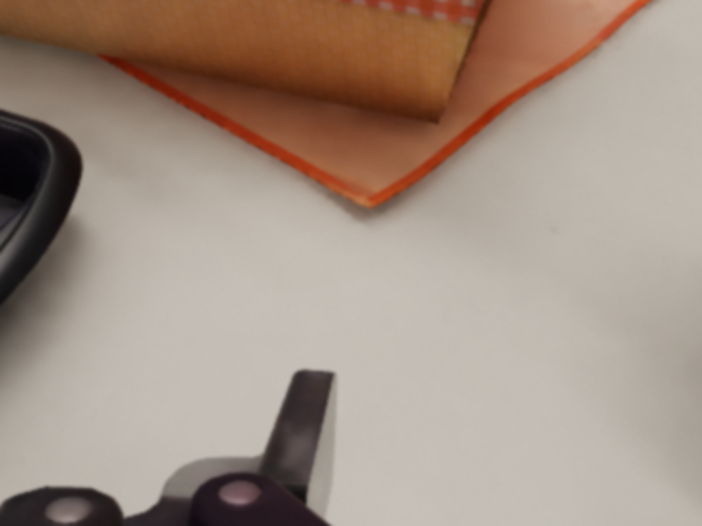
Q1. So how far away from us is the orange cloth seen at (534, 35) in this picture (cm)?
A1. Somewhere near 46.6 cm.

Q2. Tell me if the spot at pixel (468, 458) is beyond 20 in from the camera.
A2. no

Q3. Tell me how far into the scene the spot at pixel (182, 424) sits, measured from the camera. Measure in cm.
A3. Looks like 30.9 cm.

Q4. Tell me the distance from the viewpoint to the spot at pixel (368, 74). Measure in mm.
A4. Looks like 405 mm.

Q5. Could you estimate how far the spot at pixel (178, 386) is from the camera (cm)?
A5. It's about 32.0 cm away.

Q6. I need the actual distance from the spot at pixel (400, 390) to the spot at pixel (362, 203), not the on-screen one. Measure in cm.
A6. Somewhere around 8.5 cm.

